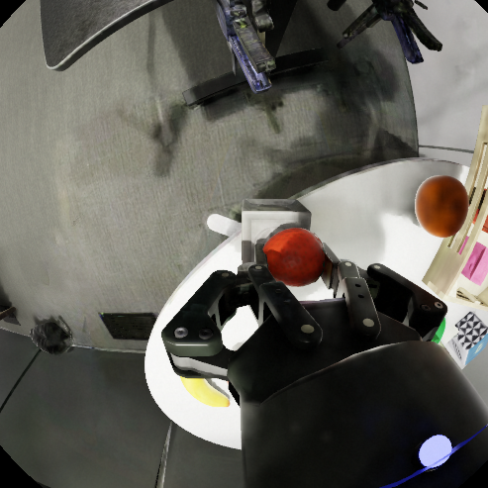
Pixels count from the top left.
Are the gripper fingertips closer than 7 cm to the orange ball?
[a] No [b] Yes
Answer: a
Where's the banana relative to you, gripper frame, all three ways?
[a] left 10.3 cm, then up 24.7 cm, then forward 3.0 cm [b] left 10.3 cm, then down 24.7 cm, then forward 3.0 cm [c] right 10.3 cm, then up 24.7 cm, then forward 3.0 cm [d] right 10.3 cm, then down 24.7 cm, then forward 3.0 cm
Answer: b
